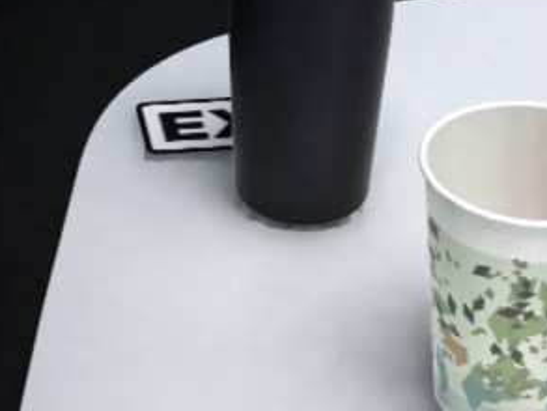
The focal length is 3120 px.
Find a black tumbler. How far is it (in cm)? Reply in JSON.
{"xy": [301, 96], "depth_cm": 131.9}
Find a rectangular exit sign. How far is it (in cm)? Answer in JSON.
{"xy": [206, 126], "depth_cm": 142.0}
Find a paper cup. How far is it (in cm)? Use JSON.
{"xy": [534, 309], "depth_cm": 120.9}
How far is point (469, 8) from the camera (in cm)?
153.6
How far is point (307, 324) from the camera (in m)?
1.306
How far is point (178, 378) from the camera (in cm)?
126.8
